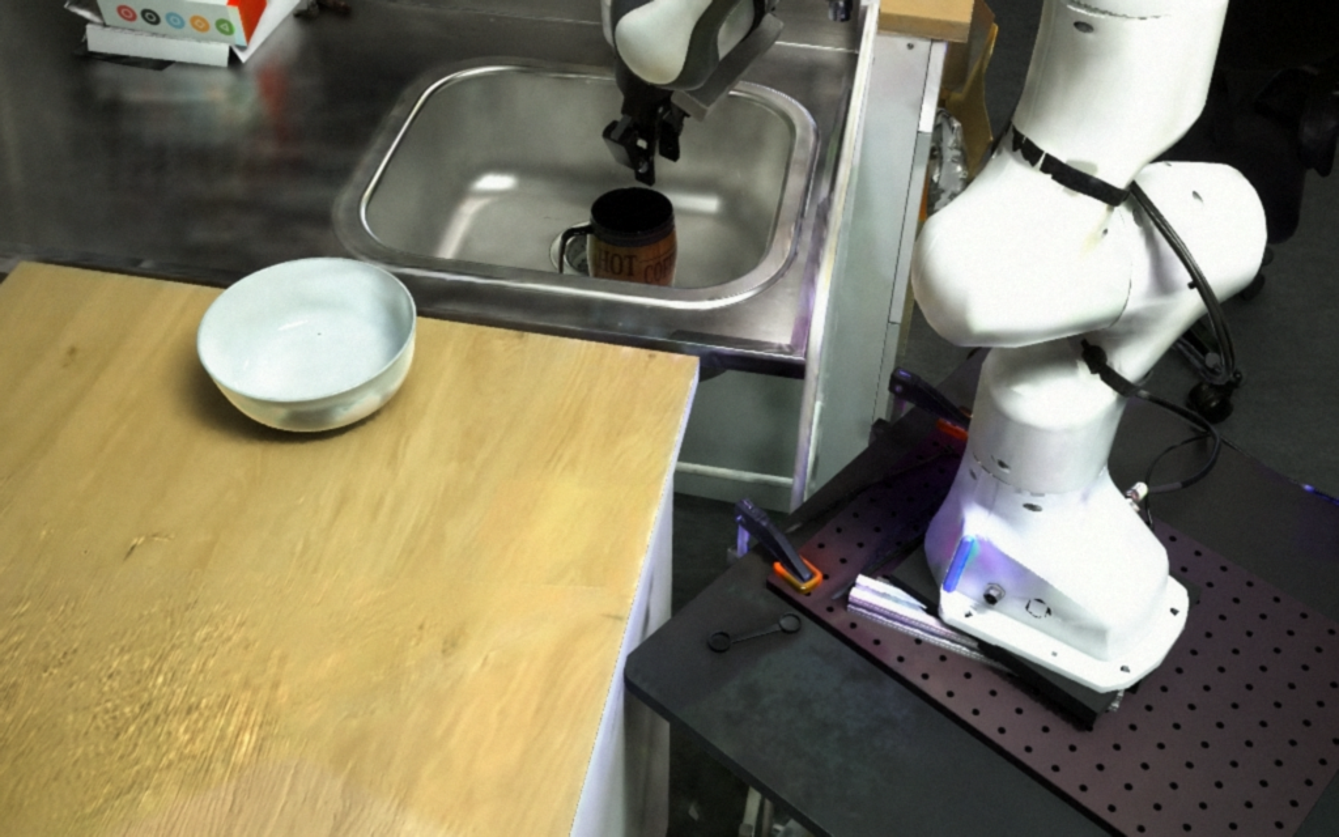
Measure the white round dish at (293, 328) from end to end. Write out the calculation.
Real span ≈ 17.9 cm
Endpoints: (196, 344), (414, 344)
Span in the image = 414 − 196 = 218 px
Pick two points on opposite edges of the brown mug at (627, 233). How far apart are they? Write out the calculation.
Real span ≈ 10.6 cm
Endpoints: (576, 227), (677, 239)
Span in the image = √((677 − 576)² + (239 − 227)²) = 102 px
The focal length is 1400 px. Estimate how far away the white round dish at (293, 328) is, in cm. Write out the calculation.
Depth = focal length × real span ÷ span in the image = 1400 × 17.9 ÷ 218 = 115.0 cm
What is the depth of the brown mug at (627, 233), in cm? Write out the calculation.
Depth = focal length × real span ÷ span in the image = 1400 × 10.6 ÷ 102 = 145.5 cm
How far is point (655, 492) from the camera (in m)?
1.117
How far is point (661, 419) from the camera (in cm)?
117.5
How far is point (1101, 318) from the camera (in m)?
0.959
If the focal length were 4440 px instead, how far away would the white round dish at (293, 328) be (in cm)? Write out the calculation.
Depth = focal length × real span ÷ span in the image = 4440 × 17.9 ÷ 218 = 364.6 cm
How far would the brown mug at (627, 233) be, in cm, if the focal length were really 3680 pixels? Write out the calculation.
Depth = focal length × real span ÷ span in the image = 3680 × 10.6 ÷ 102 = 382.4 cm
